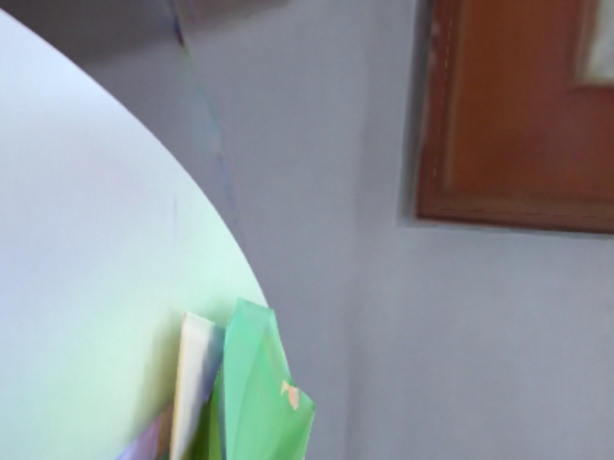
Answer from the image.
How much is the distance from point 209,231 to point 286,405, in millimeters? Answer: Roughly 121mm.
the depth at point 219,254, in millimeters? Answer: Roughly 247mm.
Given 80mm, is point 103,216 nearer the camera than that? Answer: No.
